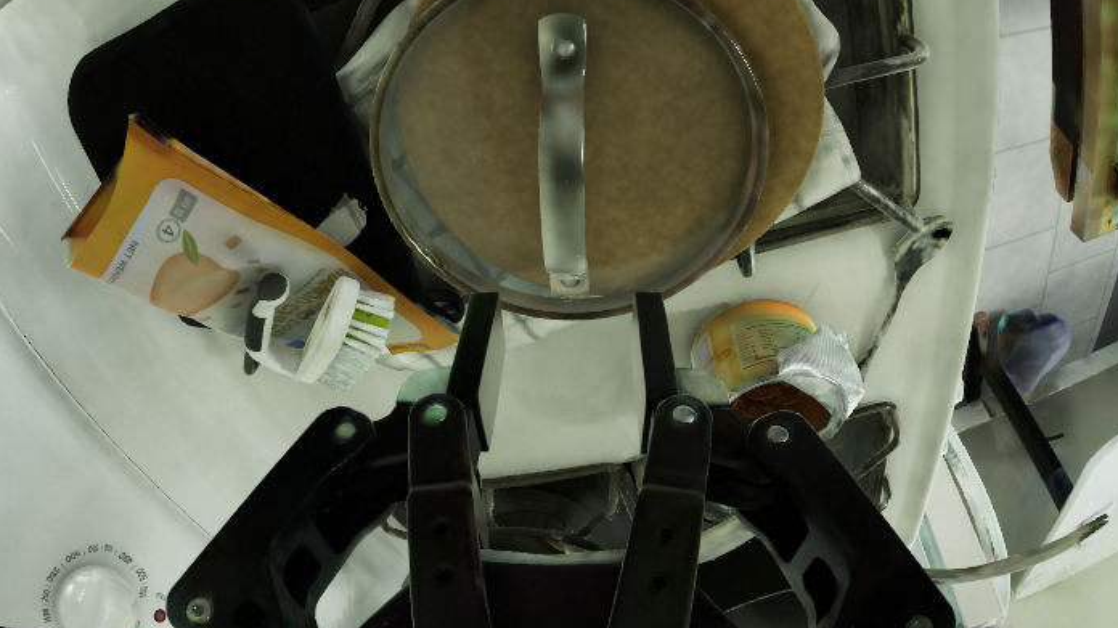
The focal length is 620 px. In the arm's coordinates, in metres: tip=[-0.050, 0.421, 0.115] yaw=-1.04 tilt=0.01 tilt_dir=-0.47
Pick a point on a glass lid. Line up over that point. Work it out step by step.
Glass lid: at (497, 122)
Spot straight below the gripper: (569, 207)
Offset right in the image ≈ -0.027 m
Offset up in the image ≈ 0.017 m
Image right, in the arm's axes = (cos(yaw), sin(yaw)) = (cos(-1.04), sin(-1.04)) = (0.506, -0.862)
Image up, in the arm's axes = (-sin(yaw), cos(yaw)) = (0.862, 0.506)
Move = offset right × image right + offset up × image up = -0.027 × (0.506, -0.862) + 0.017 × (0.862, 0.506) = (0.001, 0.032) m
New position = tip + move = (-0.050, 0.421) + (0.001, 0.032) = (-0.049, 0.453) m
Length of the move = √(0.001² + 0.032²) = 0.032 m
Lined up to begin with (within 0.02 m)? 0.032 ≥ 0.02, so no
